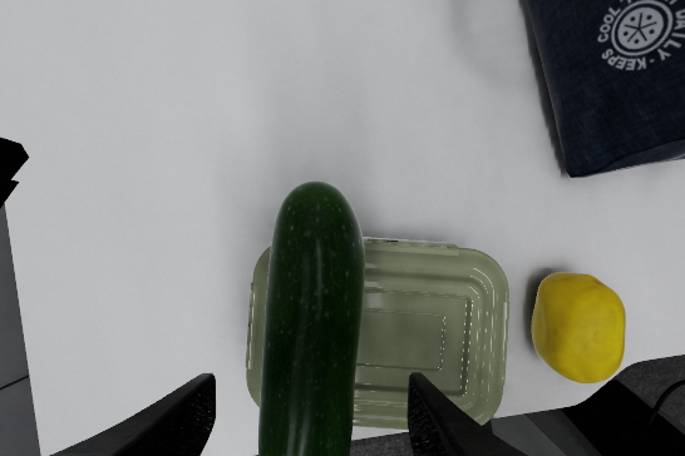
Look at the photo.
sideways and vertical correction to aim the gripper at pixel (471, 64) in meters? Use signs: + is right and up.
0.109, 0.183
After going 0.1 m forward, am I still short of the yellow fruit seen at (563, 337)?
No
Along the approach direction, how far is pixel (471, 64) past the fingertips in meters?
0.114
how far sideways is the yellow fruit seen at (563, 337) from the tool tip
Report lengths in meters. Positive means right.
0.148
